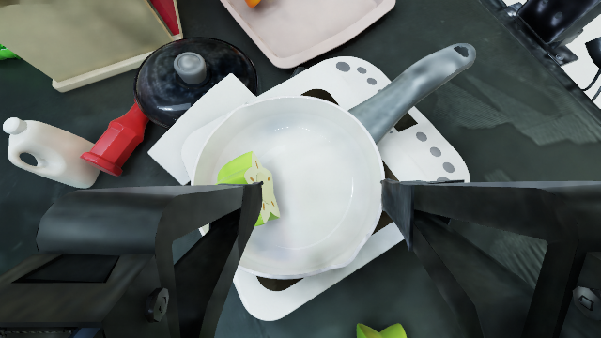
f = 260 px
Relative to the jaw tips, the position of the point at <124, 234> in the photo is lower.
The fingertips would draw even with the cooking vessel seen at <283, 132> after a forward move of 8 cm.
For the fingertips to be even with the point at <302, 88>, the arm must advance 11 cm.
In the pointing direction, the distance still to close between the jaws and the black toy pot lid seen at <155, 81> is 14 cm.
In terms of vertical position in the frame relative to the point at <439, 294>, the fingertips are further up.
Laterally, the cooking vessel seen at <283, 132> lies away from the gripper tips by 2 cm left.
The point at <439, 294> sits 18 cm from the camera.
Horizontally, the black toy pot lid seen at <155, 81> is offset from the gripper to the left.
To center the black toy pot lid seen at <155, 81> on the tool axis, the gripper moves 14 cm left and 5 cm up.
